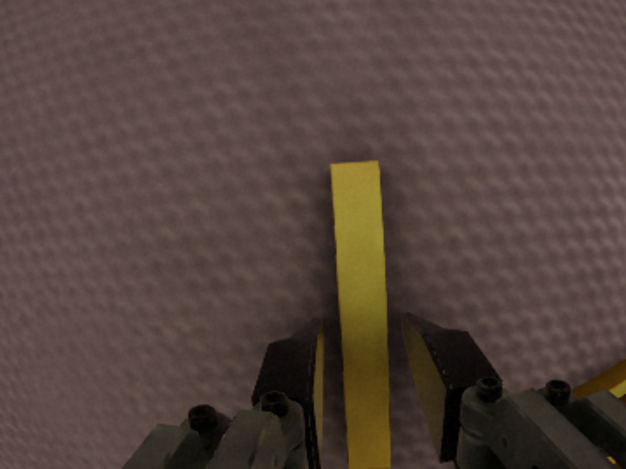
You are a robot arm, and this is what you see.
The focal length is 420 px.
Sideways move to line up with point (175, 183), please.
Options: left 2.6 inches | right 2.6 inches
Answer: left 2.6 inches
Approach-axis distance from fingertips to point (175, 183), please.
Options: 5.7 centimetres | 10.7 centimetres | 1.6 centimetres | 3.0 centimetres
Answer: 1.6 centimetres
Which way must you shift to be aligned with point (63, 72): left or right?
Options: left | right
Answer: left
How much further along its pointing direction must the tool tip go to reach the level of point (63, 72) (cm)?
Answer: 2.5 centimetres
